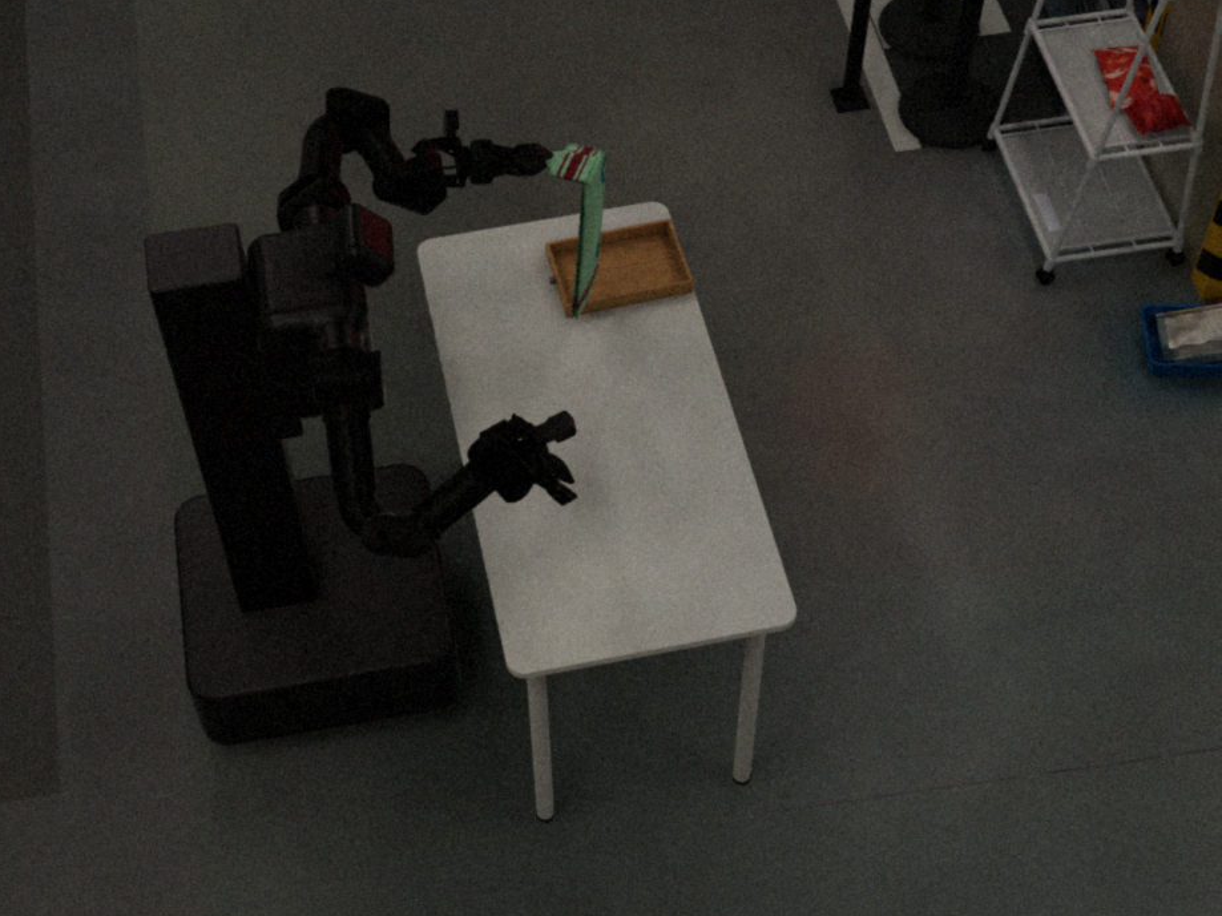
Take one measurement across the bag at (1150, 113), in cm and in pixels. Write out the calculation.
Actual span ≈ 13.4 cm
Edge pixels: (1128, 118), (1181, 107)
Apparent span = √((1181 − 1128)² + (118 − 107)²) = 54 px
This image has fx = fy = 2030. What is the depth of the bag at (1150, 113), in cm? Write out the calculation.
Depth = focal length × actual span ÷ apparent span = 2030 × 13.4 ÷ 54 = 503.7 cm
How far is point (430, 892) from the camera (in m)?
4.63
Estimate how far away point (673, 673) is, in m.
4.96
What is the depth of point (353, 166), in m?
6.00
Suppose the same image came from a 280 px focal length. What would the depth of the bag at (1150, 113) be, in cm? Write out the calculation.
Depth = focal length × actual span ÷ apparent span = 280 × 13.4 ÷ 54 = 69.5 cm
